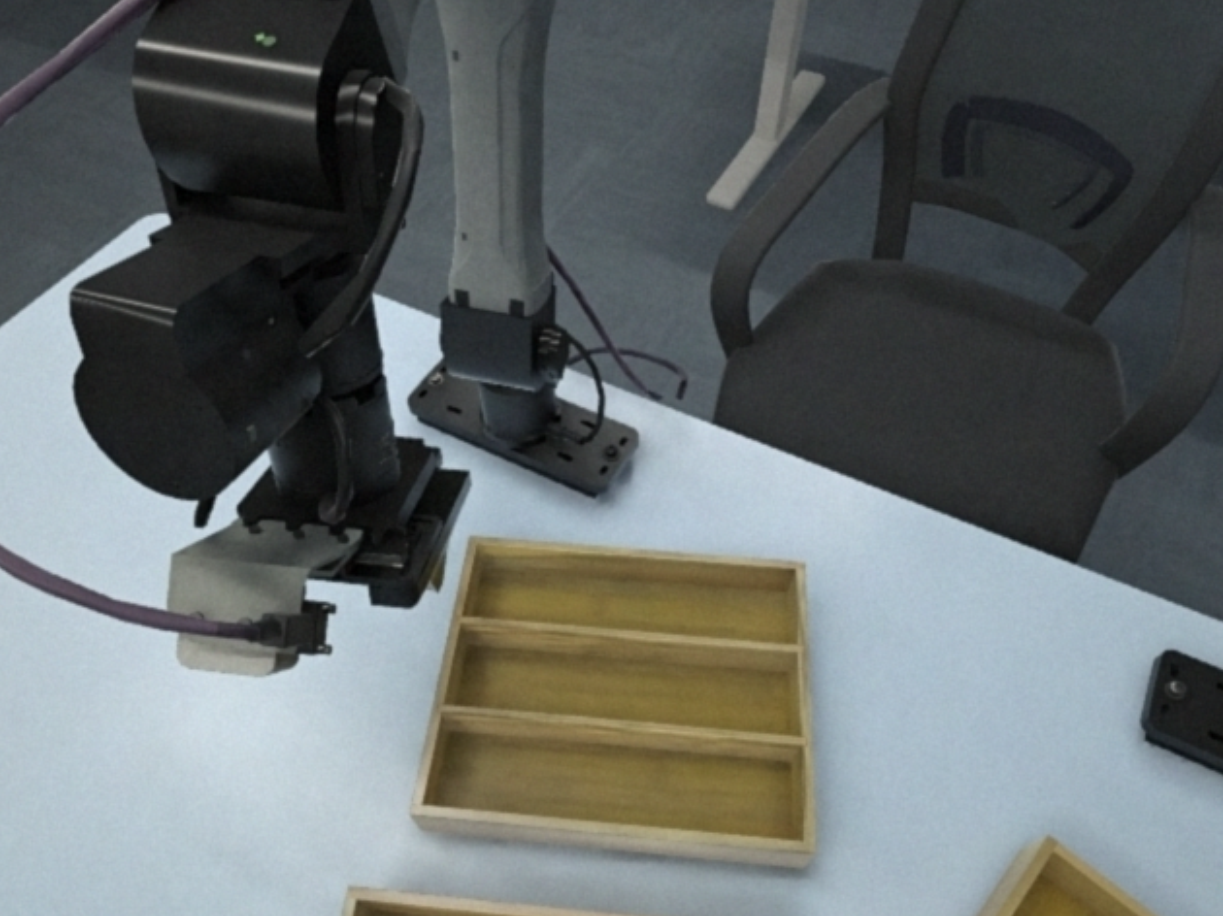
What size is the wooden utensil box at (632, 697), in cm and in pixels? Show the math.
Physical span ≈ 25.2 cm
Endpoints: (439, 679), (811, 715)
Span in the image = sqrt((811 - 439)^2 + (715 - 679)^2) = 374 px
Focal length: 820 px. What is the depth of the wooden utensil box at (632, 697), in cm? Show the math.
Depth = focal length * physical span / span in the image = 820 * 25.2 / 374 = 55.3 cm
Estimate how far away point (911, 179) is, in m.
1.23
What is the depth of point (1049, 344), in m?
1.15
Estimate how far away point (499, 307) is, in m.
0.56
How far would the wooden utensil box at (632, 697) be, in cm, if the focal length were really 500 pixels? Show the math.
Depth = focal length * physical span / span in the image = 500 * 25.2 / 374 = 33.7 cm
